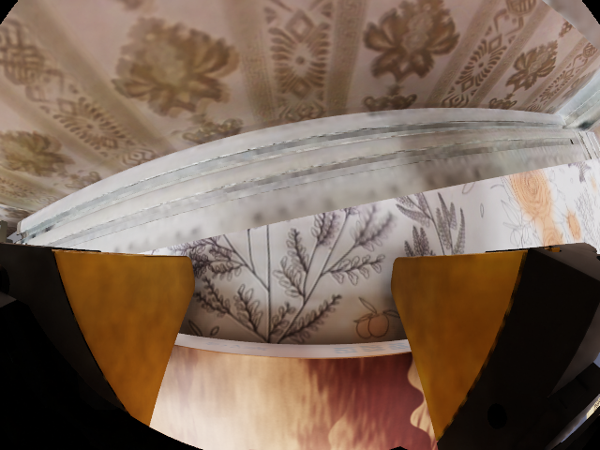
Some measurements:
hand lateral shift for the point at (99, 159): left by 16.0 centimetres
TCP lateral offset to the point at (325, 222): right by 1.4 centimetres
the point at (92, 64) side relative to gripper (left/right): left
depth to the point at (92, 64): 7.5 centimetres
fingertips to the point at (325, 222) along approach axis: 1.4 centimetres
the point at (99, 159) forward distance from tips along the tool axis: 7.7 centimetres
